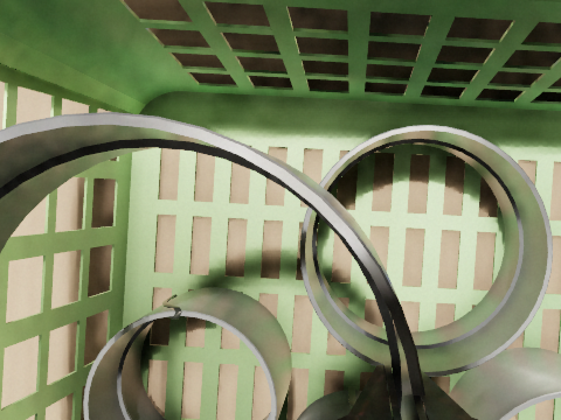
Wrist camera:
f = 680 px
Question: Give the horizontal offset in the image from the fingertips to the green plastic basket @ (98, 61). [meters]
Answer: left: 0.103 m

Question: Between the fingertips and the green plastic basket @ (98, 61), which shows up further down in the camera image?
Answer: the fingertips

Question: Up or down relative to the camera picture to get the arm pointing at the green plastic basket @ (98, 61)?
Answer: up

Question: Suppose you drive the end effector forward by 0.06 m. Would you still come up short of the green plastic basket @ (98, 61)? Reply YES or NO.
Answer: YES

